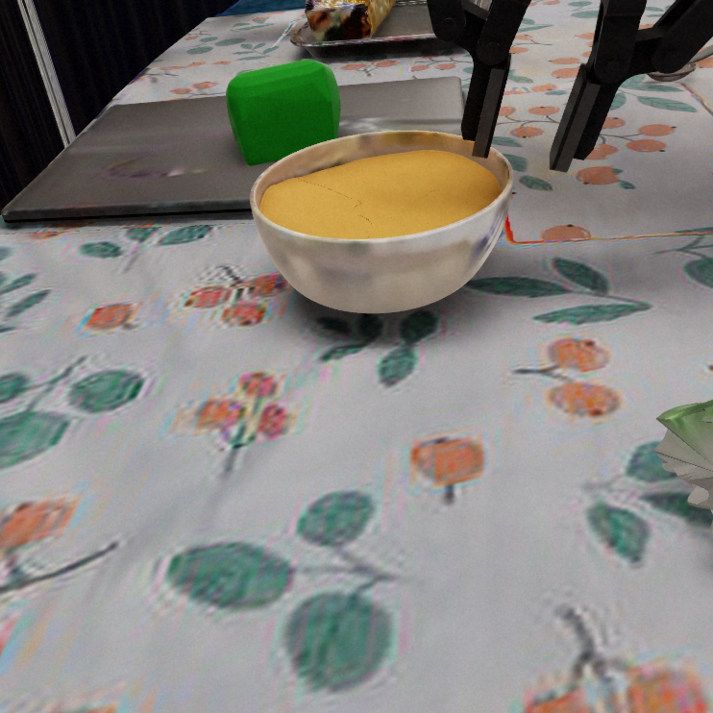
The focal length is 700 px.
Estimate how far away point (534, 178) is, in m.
0.43
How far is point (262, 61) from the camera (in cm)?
72.1
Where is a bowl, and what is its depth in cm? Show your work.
Position in the image: (419, 256)
Edge pixels: (254, 221), (505, 221)
Size in the image = 505 − 254 = 251 px
Actual size ≈ 10.6 cm
Depth = focal length × actual size ÷ size in the image = 700 × 10.6 ÷ 251 = 29.6 cm
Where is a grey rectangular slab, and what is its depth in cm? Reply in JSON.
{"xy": [122, 173], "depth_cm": 49.4}
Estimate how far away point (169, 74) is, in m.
0.73
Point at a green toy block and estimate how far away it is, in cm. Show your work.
Position in the image: (291, 101)
Edge pixels: (230, 122), (340, 99)
Size in the image = √((340 − 230)² + (122 − 99)²) = 112 px
Actual size ≈ 7.6 cm
Depth = focal length × actual size ÷ size in the image = 700 × 7.6 ÷ 112 = 47.5 cm
